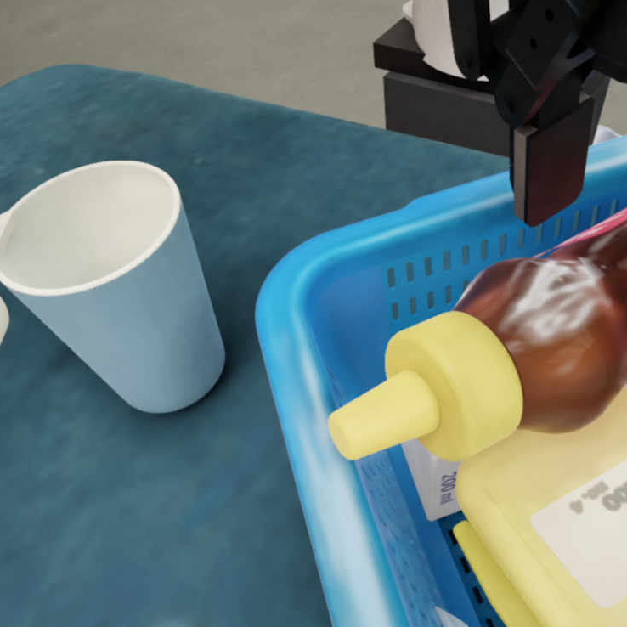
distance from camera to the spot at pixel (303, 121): 18.0 inches
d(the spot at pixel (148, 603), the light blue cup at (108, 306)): 5.0 inches
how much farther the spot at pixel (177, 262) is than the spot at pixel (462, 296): 2.4 inches
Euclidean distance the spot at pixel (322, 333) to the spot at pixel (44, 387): 7.7 inches
